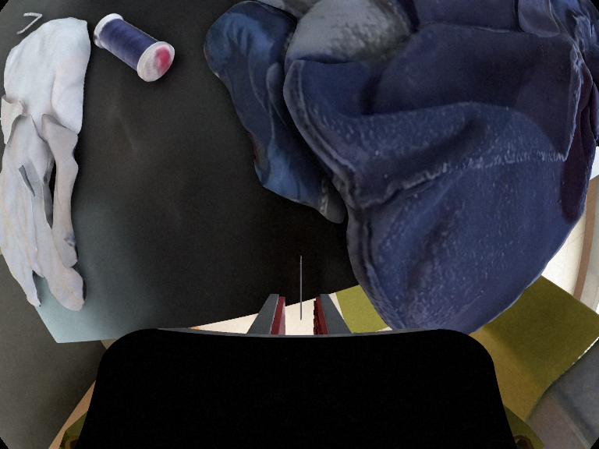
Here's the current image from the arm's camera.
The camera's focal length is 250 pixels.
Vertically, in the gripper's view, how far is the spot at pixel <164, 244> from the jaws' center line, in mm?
up: 35
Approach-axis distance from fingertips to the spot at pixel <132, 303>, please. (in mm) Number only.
24
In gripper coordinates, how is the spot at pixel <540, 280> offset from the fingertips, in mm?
right: 339, down: 37, forward: 109
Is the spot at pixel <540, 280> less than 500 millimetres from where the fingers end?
yes
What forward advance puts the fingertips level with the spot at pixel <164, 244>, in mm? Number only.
14
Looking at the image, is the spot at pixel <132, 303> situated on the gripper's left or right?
left
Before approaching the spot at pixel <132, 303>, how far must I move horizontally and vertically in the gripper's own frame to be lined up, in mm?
left: 120, down: 11
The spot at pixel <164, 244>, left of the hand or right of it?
left
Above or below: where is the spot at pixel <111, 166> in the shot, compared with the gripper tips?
above
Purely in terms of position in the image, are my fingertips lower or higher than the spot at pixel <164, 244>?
lower
